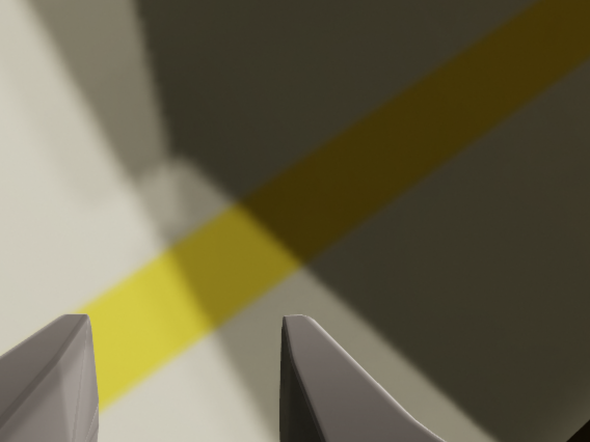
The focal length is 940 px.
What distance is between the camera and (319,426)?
0.06m

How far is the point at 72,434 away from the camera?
0.282 feet

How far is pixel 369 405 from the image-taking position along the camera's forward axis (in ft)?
0.23

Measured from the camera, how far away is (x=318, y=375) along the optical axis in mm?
76

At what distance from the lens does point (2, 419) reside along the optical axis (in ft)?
0.21

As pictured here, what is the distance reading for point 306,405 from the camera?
7.0cm

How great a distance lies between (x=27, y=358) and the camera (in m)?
0.08

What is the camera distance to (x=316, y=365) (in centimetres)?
7.8

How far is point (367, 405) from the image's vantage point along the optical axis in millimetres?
69
